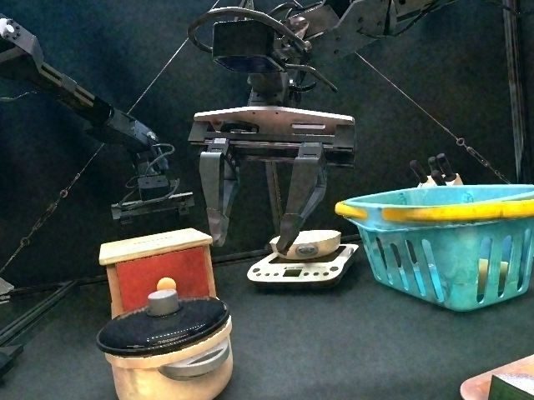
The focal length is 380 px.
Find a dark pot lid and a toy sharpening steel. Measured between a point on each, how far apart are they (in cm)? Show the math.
Dark pot lid: at (138, 331), depth ~ 31.7 cm
Toy sharpening steel: at (450, 175), depth ~ 71.8 cm
Offset in the image plane ~ 47.4 cm
Depth offset = 71.8 - 31.7 = 40.1 cm
Total distance = sqrt(offset in the image plane**2 + depth offset**2) = sqrt(47.4**2 + 40.1**2) = 62.1 cm
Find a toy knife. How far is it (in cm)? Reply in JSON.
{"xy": [424, 178], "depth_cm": 75.7}
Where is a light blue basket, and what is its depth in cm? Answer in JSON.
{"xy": [437, 230], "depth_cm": 41.4}
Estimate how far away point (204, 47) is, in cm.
30.0
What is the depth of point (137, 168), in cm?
75.4
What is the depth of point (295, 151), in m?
0.353
